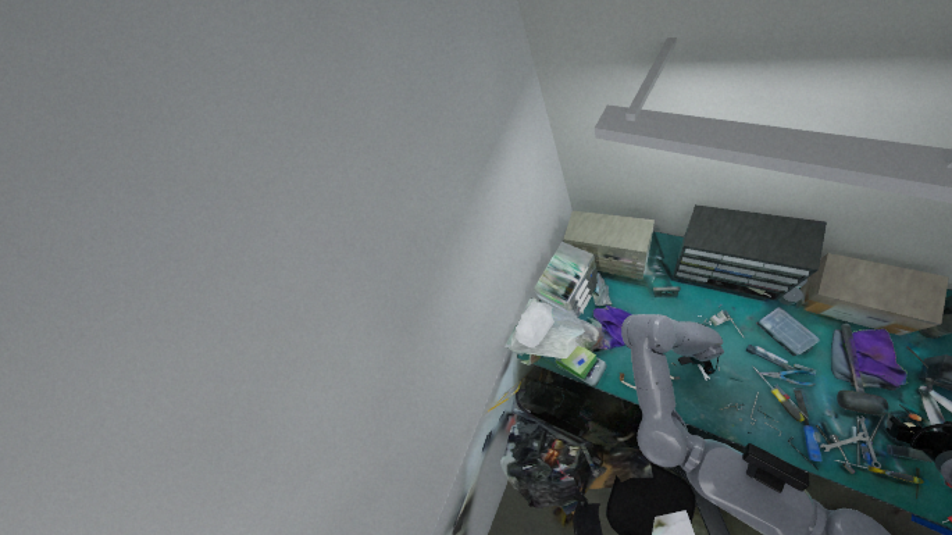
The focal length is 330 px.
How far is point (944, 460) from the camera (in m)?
0.73
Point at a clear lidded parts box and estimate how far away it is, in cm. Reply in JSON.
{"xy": [792, 334], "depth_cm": 119.7}
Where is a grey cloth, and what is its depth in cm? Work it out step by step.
Pixel: (844, 370)
Opposite edges: (832, 333), (844, 380)
Size in pixels = sqrt((844 - 832)**2 + (380 - 333)**2) = 49 px
Actual size ~ 16.1 cm
Depth = focal length * actual size / size in pixels = 330 * 16.1 / 49 = 108.4 cm
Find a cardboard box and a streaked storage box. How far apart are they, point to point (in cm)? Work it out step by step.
Cardboard box: at (831, 288), depth ~ 110.8 cm
Streaked storage box: at (560, 281), depth ~ 130.0 cm
Gap across the image ~ 86.7 cm
Depth gap = 130.0 - 110.8 = 19.2 cm
Distance = sqrt(gap across the image**2 + depth gap**2) = sqrt(86.7**2 + 19.2**2) = 88.8 cm
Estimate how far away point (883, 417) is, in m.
1.07
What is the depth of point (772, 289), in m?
1.23
